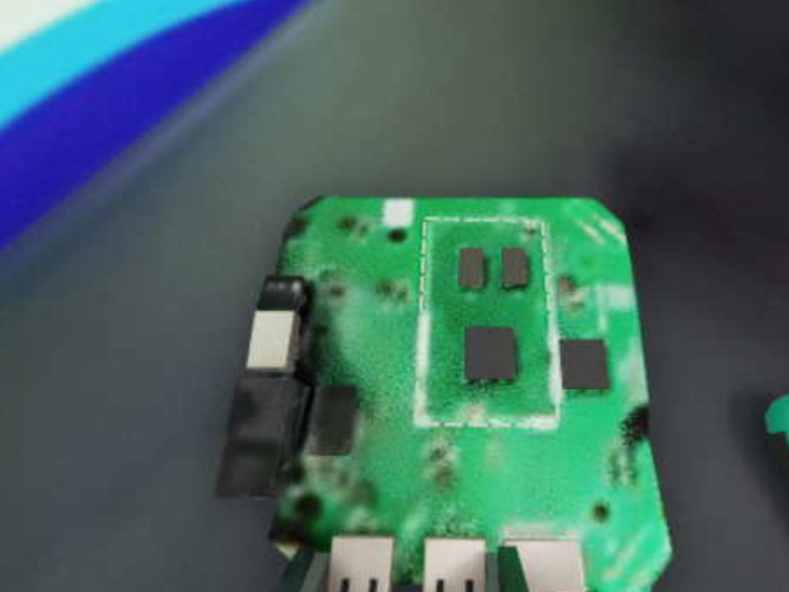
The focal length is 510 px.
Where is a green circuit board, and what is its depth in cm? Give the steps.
Position in the image: (452, 350)
Edges: (230, 408), (648, 408)
Apparent size = 648 - 230 = 418 px
Real size ≈ 10.3 cm
Depth = focal length × real size / apparent size = 510 × 10.3 / 418 = 12.6 cm
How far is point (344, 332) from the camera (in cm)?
13.8
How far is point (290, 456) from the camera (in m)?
0.12
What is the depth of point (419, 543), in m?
0.12
